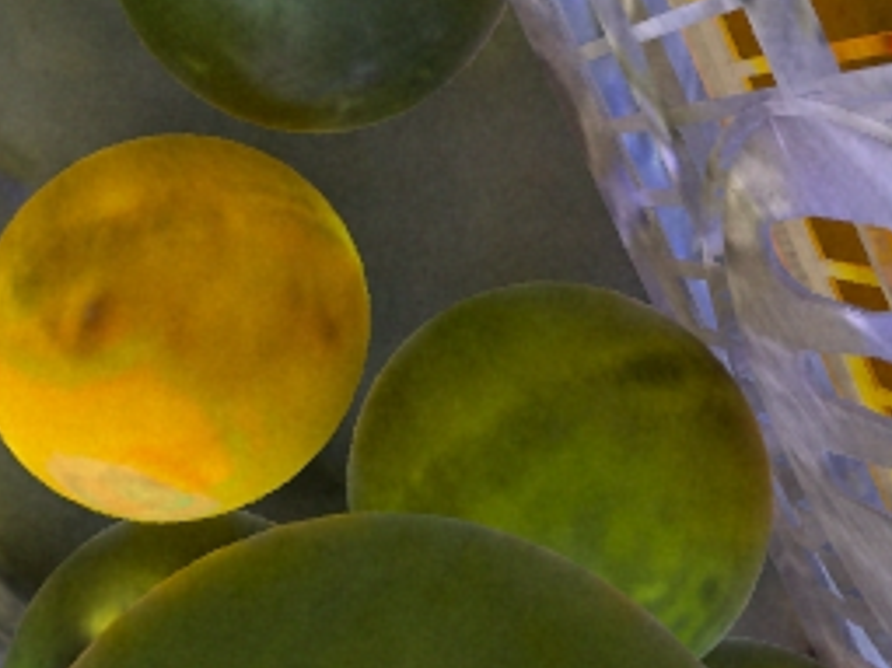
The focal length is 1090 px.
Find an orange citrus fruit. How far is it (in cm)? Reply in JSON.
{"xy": [155, 295], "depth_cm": 13.6}
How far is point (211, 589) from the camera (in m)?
0.075
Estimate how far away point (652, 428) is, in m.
0.141
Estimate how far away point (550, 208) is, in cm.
19.6
